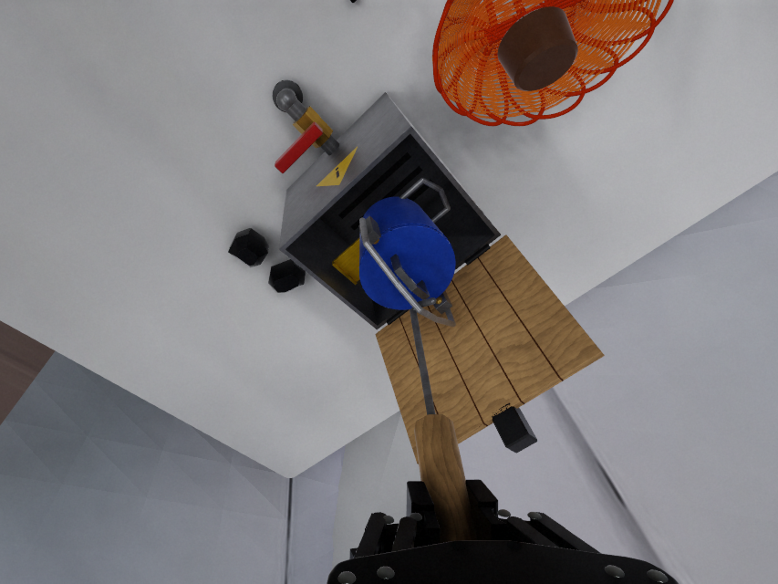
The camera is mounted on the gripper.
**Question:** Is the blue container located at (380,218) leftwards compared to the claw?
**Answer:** Yes

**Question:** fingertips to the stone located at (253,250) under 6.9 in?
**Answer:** No

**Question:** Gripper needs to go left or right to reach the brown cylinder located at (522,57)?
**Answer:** I'd say right.

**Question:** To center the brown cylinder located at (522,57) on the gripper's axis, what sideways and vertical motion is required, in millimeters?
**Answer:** The gripper should go 94 mm right and 261 mm up.

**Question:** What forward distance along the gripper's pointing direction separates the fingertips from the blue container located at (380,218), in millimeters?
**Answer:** I'd say 129 mm.

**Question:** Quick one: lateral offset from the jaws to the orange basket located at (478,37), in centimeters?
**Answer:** Should be 7.0 cm right.

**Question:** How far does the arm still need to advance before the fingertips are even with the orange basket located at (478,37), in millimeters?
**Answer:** Estimated 183 mm.

